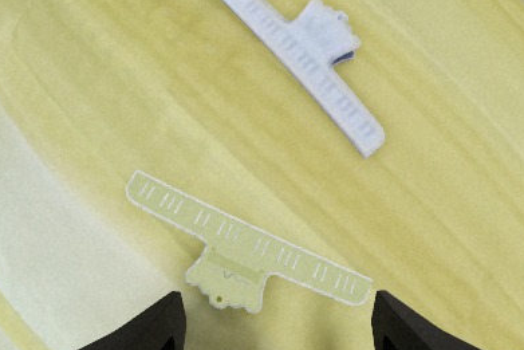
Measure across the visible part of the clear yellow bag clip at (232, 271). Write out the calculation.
Physical size: about 4.7 cm
Endpoints: (216, 306), (254, 226)
Size in the image = sqrt((254 - 216)^2 + (306 - 226)^2) = 89 px
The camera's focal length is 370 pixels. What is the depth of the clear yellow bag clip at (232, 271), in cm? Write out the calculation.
Depth = focal length * physical size / size in the image = 370 * 4.7 / 89 = 19.5 cm
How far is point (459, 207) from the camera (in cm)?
20.9
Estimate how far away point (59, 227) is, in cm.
18.9
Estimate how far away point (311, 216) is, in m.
0.201
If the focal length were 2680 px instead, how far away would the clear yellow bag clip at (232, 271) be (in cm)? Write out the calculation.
Depth = focal length * physical size / size in the image = 2680 * 4.7 / 89 = 141.5 cm
